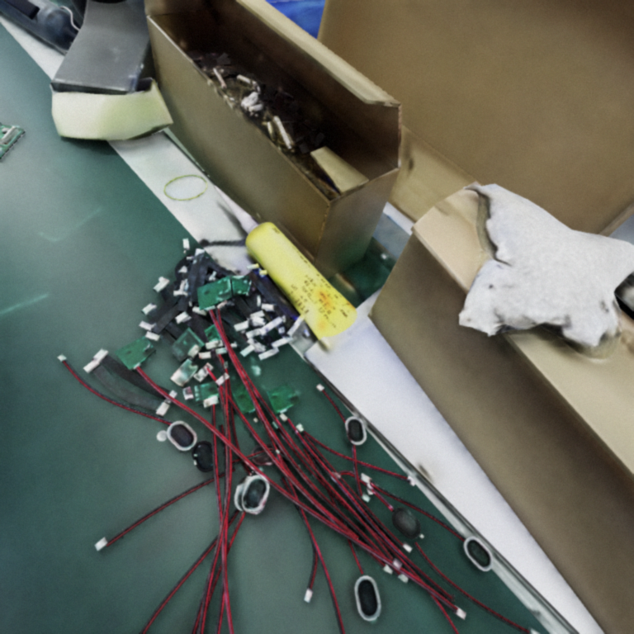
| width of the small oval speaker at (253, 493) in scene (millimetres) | 13 |
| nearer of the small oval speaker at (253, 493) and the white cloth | white cloth |
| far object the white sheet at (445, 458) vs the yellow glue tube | yellow glue tube |
